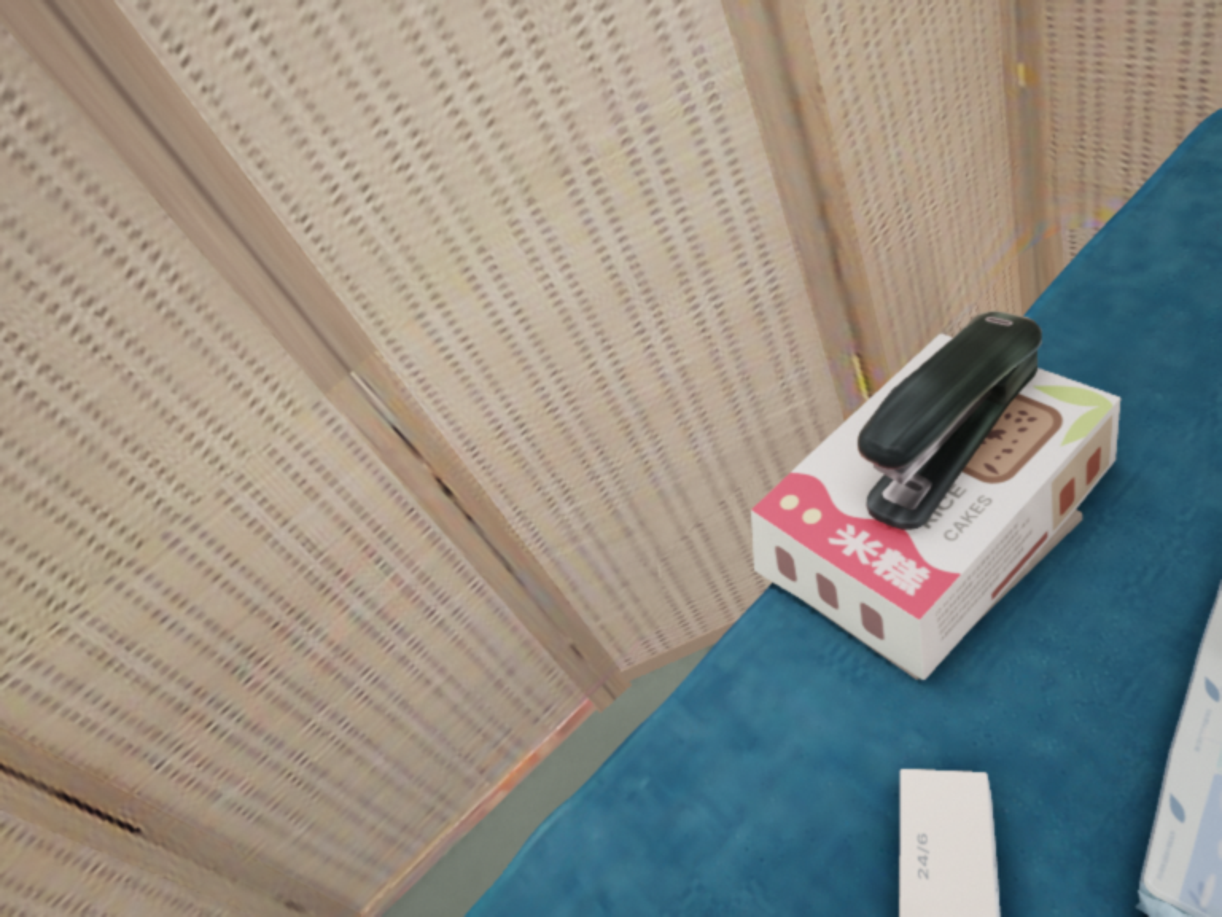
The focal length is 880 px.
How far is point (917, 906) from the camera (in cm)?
36.6
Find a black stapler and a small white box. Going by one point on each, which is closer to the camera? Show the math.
Black stapler: at (926, 429), depth ≈ 42.4 cm
Small white box: at (955, 825), depth ≈ 38.0 cm
Compare the depths: 38.0 < 42.4
Closer to the camera: small white box
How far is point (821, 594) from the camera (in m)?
0.48
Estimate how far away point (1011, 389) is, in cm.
45.9
